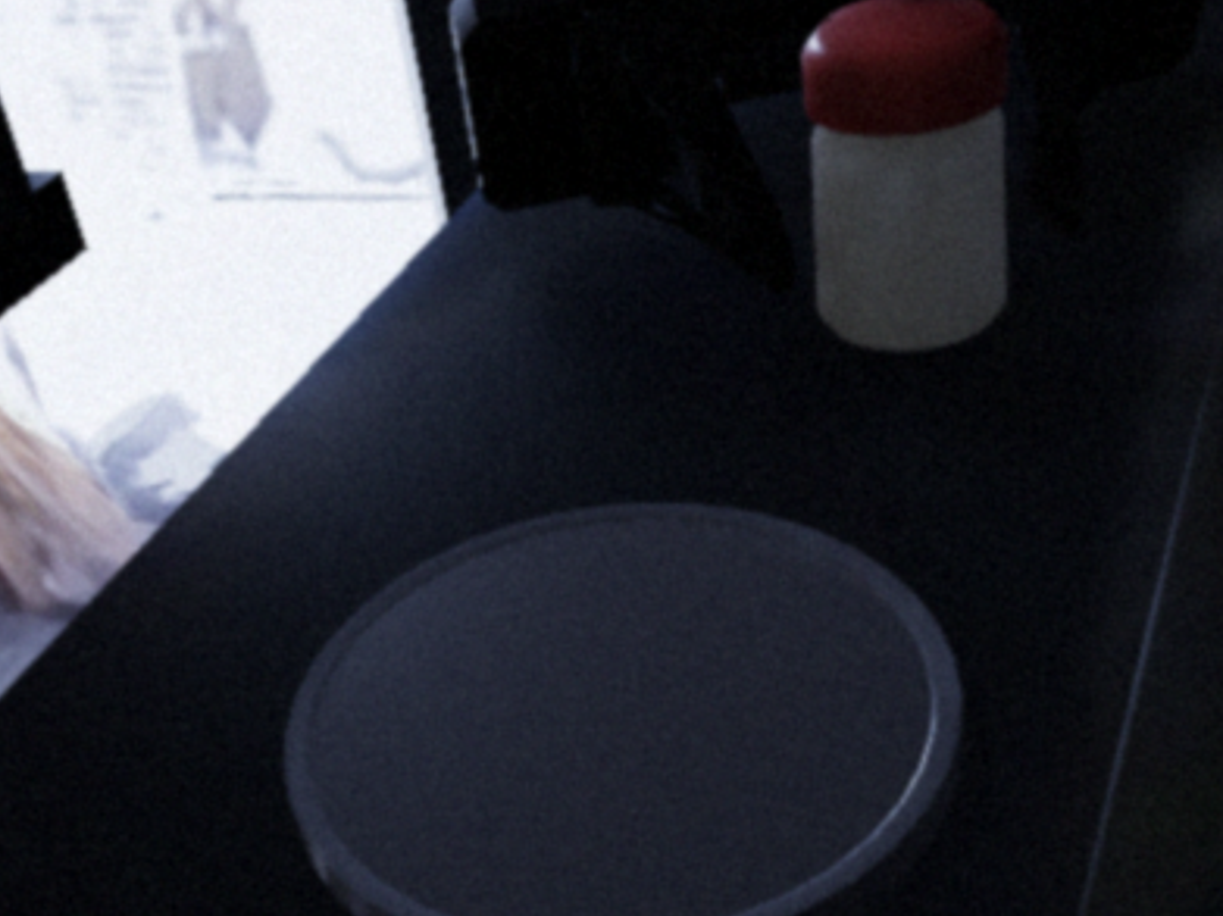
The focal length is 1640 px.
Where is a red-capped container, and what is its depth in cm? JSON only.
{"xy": [880, 76], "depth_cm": 33.3}
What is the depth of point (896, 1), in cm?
35.2
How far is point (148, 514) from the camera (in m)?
1.889
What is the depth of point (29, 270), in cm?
44.7
